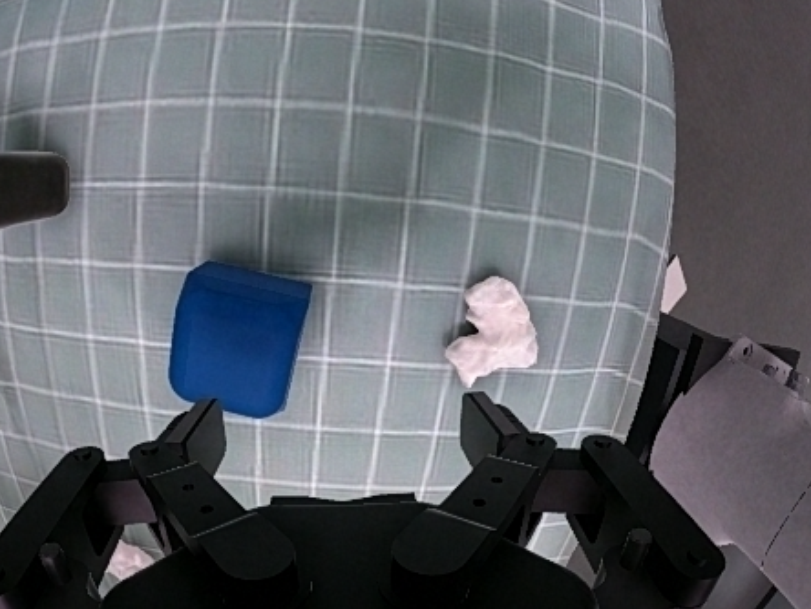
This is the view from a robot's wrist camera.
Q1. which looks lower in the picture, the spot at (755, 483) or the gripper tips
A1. The spot at (755, 483) is lower in the picture.

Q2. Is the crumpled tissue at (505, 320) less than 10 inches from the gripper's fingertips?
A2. Yes.

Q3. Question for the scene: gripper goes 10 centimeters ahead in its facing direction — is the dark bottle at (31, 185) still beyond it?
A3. No.

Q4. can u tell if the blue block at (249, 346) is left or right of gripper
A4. My answer: left.

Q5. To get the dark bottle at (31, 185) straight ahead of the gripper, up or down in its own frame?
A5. Shift up.

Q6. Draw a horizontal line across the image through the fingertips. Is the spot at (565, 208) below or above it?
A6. In the image, the spot at (565, 208) is above the fingertips.

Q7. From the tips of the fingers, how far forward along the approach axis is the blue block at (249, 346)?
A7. Something like 4.0 centimeters.

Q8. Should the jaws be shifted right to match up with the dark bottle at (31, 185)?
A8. No.

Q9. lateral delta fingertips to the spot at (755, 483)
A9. Something like 28.1 centimeters right.

